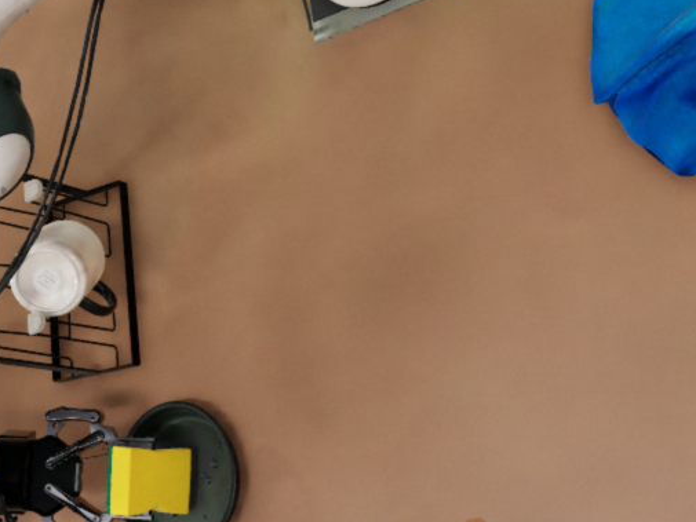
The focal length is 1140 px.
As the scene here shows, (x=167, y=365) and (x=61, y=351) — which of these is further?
(x=61, y=351)

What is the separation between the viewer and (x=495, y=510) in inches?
42.04

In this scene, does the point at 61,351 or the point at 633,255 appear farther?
the point at 61,351

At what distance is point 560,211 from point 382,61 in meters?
0.257

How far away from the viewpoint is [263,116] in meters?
1.265

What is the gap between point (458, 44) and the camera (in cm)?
115.5

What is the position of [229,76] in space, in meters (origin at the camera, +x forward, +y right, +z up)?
(1.299, -0.136, 0.213)

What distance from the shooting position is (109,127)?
4.542 ft

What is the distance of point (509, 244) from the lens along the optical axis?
1.097 metres

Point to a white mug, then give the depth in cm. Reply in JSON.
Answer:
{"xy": [37, 281], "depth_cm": 119.1}

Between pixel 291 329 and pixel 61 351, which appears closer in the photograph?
pixel 291 329

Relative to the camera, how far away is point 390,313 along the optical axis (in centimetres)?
115.0

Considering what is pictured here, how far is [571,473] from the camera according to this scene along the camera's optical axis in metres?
1.038

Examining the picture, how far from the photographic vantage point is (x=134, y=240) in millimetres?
1337

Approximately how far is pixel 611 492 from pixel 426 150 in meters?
0.368

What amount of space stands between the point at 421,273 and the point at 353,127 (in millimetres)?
178

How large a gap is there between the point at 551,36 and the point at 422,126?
15.2cm

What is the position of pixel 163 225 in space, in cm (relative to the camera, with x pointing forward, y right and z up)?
(131.7, -21.6, 4.2)
